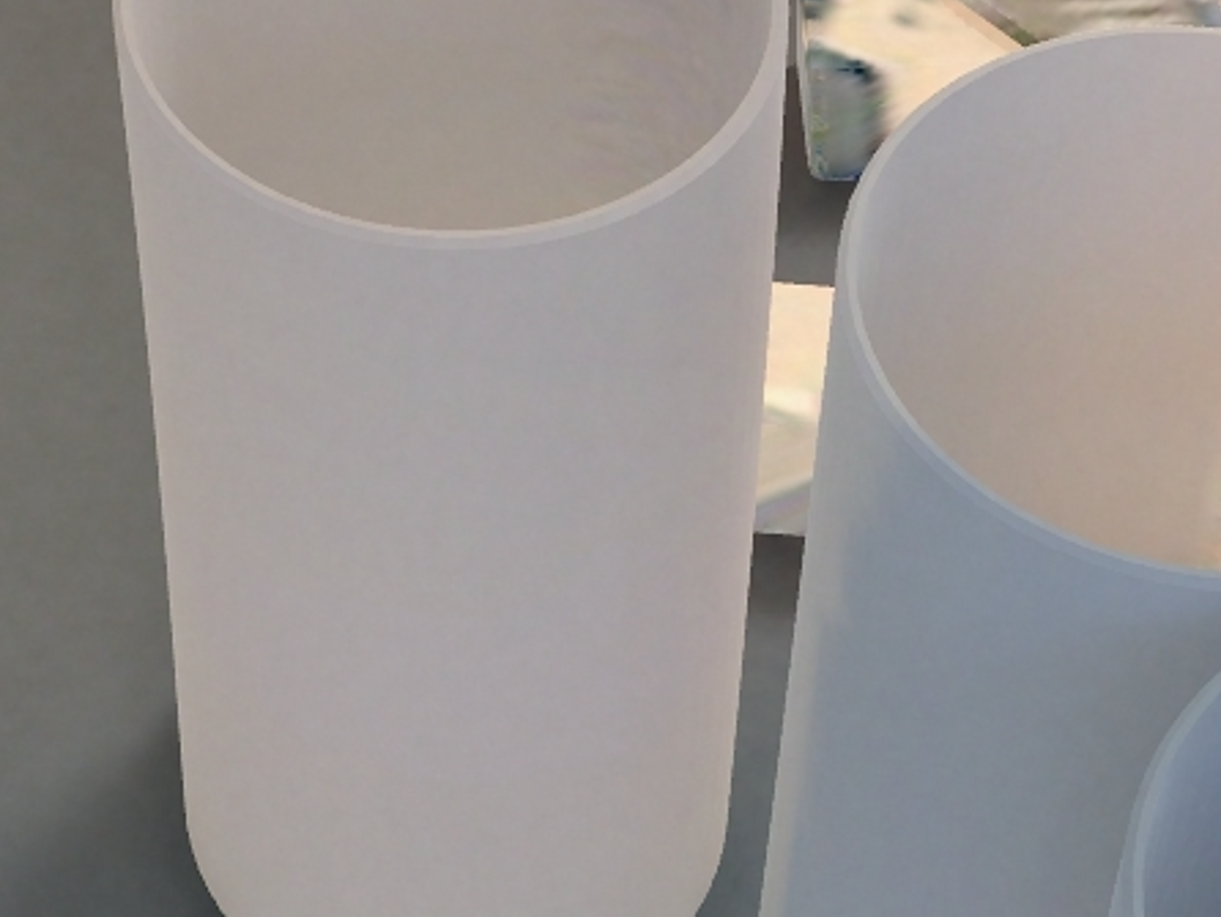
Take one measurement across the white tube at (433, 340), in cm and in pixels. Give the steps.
Physical size ≈ 7.8 cm
Edge pixels: (148, 340), (768, 340)
Apparent size = 768 - 148 = 620 px
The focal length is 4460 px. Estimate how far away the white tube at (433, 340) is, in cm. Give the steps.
Depth = focal length × physical size / apparent size = 4460 × 7.8 / 620 = 56.1 cm
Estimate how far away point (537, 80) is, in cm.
60.2
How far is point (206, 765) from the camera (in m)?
0.629
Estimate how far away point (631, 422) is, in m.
0.544
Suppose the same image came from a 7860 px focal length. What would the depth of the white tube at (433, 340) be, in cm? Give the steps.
Depth = focal length × physical size / apparent size = 7860 × 7.8 / 620 = 98.9 cm
